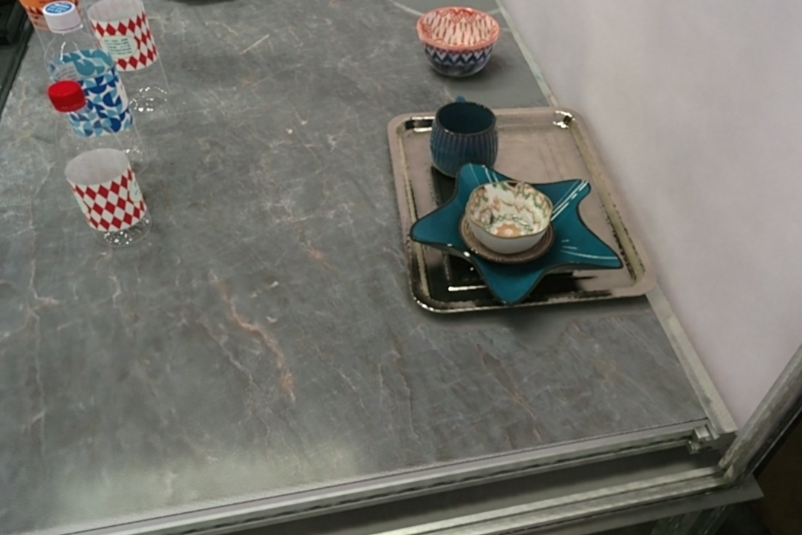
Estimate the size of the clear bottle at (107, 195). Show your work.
Actual size ≈ 15.4 cm
Opposite edges: (72, 106), (127, 245)
Apparent size = √((127 − 72)² + (245 − 106)²) = 149 px
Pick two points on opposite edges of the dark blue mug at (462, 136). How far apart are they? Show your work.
Actual size ≈ 8.0 cm
Opposite edges: (429, 136), (498, 136)
Apparent size = 498 − 429 = 69 px
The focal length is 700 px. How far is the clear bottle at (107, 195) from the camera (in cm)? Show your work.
Distance = focal length × actual size / apparent size = 700 × 15.4 / 149 = 72.3 cm
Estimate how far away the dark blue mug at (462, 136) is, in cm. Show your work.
Distance = focal length × actual size / apparent size = 700 × 8.0 / 69 = 81.2 cm
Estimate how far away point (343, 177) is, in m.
0.834
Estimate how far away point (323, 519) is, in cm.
62.4
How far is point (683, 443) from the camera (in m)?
0.657
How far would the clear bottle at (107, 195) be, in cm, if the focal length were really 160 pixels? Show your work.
Distance = focal length × actual size / apparent size = 160 × 15.4 / 149 = 16.5 cm
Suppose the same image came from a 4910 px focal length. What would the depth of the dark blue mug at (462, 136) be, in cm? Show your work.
Distance = focal length × actual size / apparent size = 4910 × 8.0 / 69 = 569.3 cm
